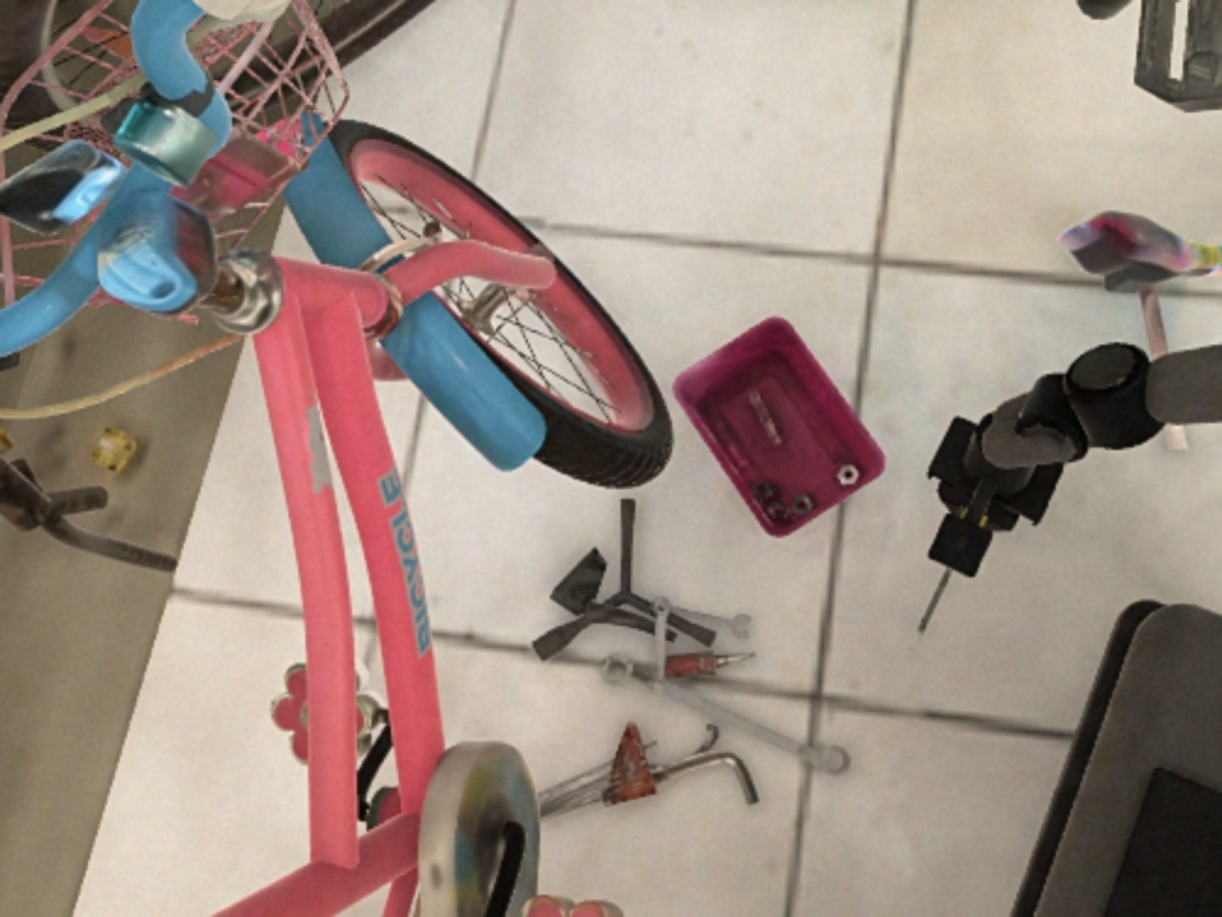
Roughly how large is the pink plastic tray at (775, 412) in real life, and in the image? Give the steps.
Real size ≈ 19.0 cm
Edges: (725, 345), (832, 505)
Size in the image = √((832 - 725)² + (505 - 345)²) = 192 px
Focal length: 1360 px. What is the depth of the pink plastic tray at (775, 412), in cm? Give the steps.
Distance from the camera = focal length · real size / size in the image = 1360 · 19.0 / 192 = 134.6 cm
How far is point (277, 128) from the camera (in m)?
0.97
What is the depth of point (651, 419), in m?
1.24
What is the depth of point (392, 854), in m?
0.96
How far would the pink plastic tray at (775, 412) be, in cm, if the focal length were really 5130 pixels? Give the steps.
Distance from the camera = focal length · real size / size in the image = 5130 · 19.0 / 192 = 507.7 cm
